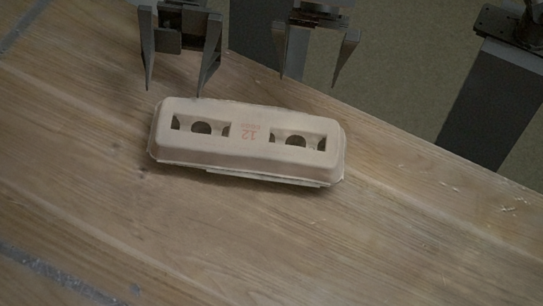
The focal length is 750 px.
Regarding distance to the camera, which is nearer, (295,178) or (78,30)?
(295,178)

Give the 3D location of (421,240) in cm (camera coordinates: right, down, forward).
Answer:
(22.5, 13.1, 112.4)

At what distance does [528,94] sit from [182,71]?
624 mm

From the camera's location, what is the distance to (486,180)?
1.19m

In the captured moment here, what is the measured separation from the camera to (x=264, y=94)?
1.24m

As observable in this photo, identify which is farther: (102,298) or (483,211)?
(483,211)

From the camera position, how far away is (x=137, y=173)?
3.765 ft

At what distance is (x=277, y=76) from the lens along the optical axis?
1263mm

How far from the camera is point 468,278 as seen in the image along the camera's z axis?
109.8 cm

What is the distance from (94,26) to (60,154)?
0.26 metres

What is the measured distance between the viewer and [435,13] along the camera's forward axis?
2534 millimetres

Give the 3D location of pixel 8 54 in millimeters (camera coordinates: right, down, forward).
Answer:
(-437, -162, 1245)

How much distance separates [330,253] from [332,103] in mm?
269

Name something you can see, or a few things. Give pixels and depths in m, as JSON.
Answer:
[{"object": "egg carton", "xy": [235, 141], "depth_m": 1.107}]

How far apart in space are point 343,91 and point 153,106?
1202 mm

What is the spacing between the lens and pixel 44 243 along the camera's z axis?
1078mm

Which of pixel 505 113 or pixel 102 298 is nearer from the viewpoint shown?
pixel 102 298

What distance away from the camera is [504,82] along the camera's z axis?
136.3cm
